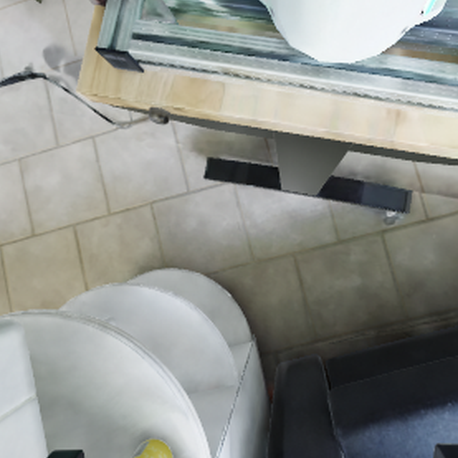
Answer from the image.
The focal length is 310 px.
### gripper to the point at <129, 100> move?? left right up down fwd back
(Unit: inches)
left by 6.2; up by 6.0; forward by 12.0

